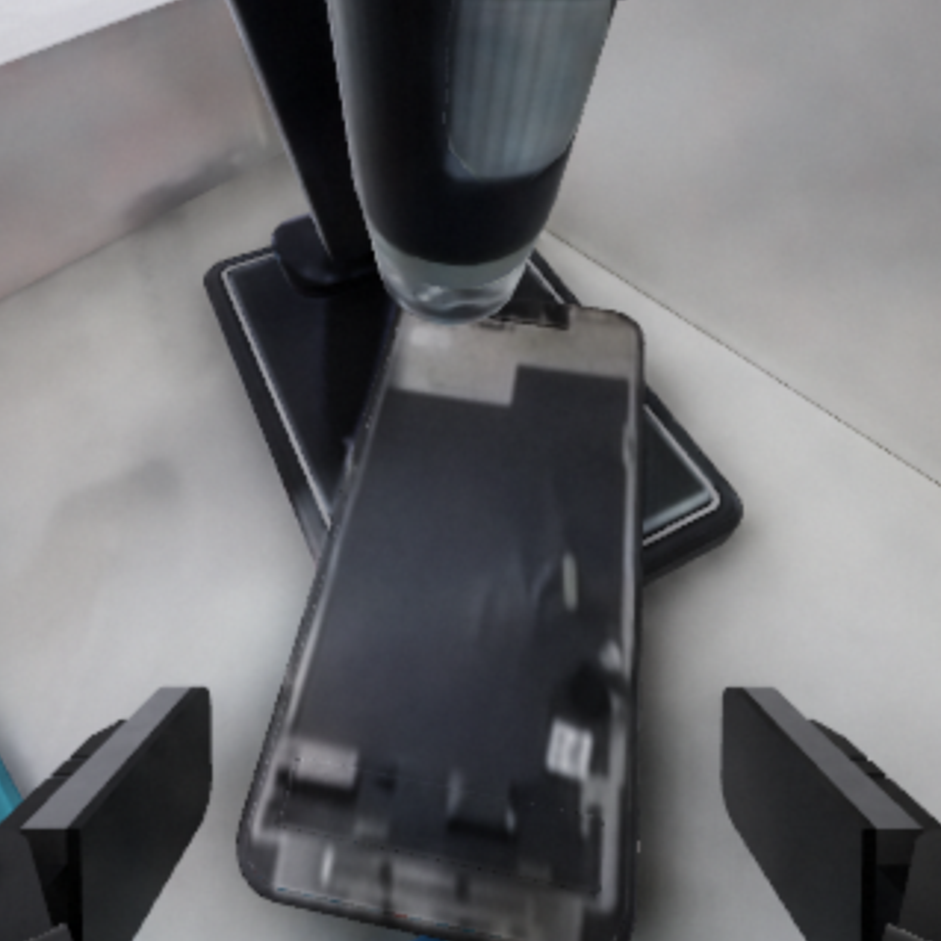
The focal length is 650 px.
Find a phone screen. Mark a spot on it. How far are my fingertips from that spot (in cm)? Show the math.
Where the fingertips would meet: pixel (466, 723), depth ~ 11.4 cm
Phone screen: pixel (376, 750), depth ~ 12.1 cm
Forward = object depth - fingertip depth = 12.1 - 11.4 = 0.7 cm
Right of the fingertips ~ -1.7 cm
Down from the fingertips ~ 0.8 cm
Straight-line distance = sqrt(forward**2 + right**2 + down**2) = sqrt(0.7**2 + (-1.7)**2 + 0.8**2) = 2.0 cm
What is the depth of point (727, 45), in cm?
14.2
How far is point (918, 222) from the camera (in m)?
0.14
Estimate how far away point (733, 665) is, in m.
0.14
